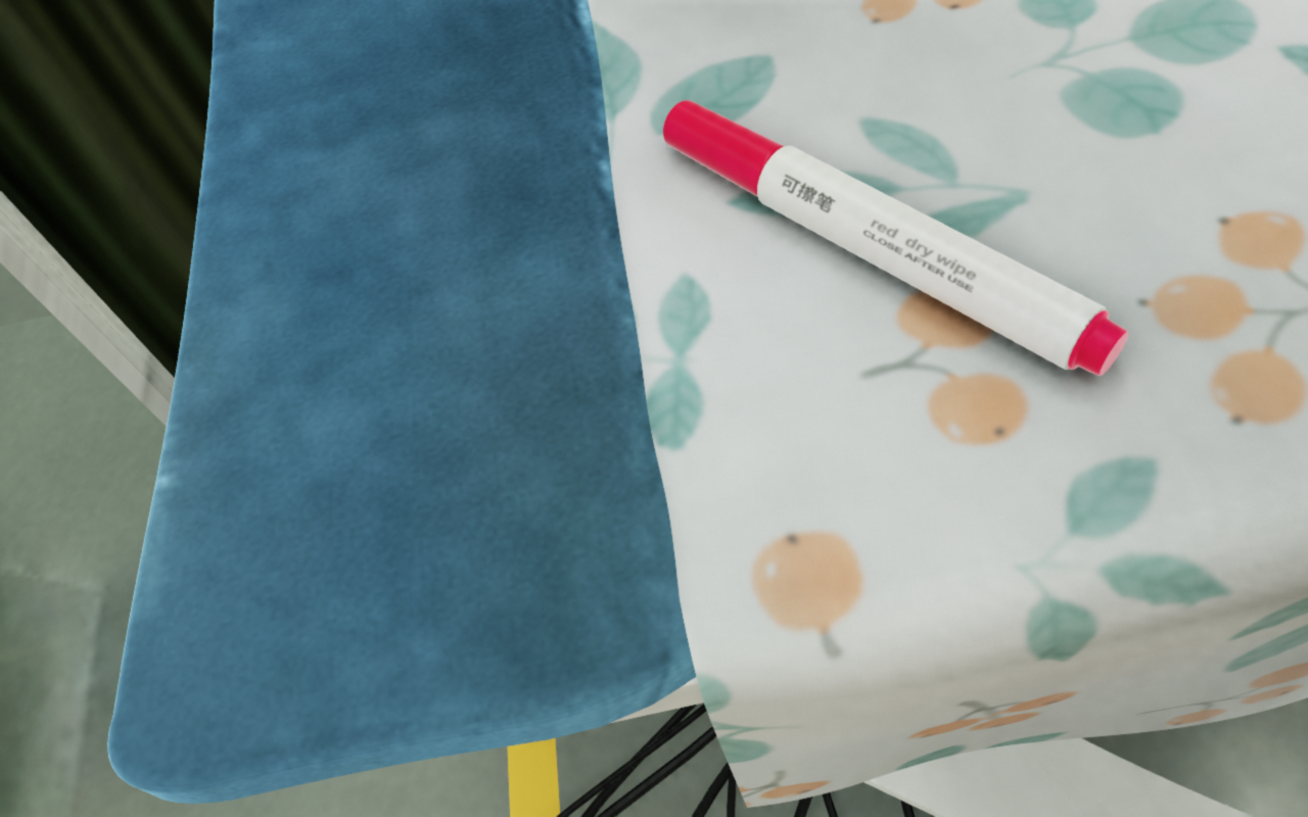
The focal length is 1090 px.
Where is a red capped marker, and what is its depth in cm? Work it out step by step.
Pixel: (1010, 302)
Endpoints: (764, 167), (1117, 355)
Apparent size = sqrt((1117 - 764)^2 + (355 - 167)^2) = 400 px
Real size ≈ 10.3 cm
Distance = focal length * real size / apparent size = 1090 * 10.3 / 400 = 28.1 cm
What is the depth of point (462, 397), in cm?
29.3
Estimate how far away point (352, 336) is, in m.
0.310
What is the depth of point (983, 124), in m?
0.315
